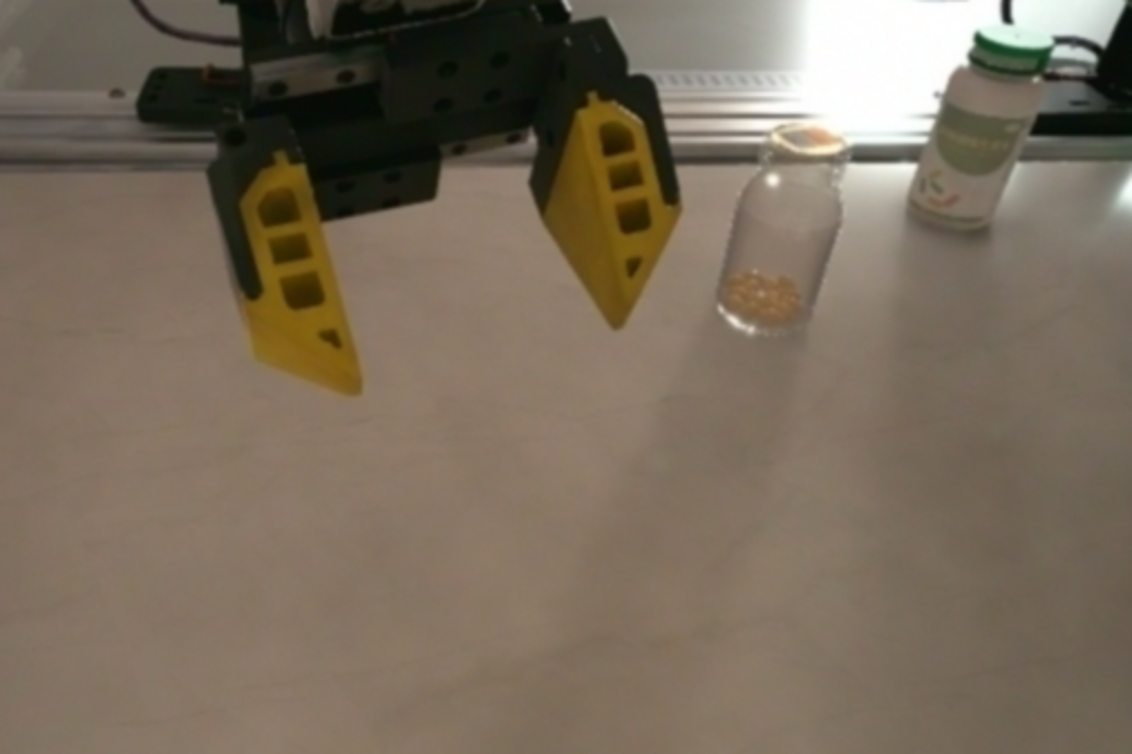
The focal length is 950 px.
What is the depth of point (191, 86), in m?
0.653
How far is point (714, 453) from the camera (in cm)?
41.0
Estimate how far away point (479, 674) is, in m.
0.322
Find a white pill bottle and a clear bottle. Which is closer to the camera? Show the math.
White pill bottle: at (972, 155), depth ≈ 53.5 cm
Clear bottle: at (786, 289), depth ≈ 45.8 cm
Comparison: 45.8 < 53.5
Closer to the camera: clear bottle
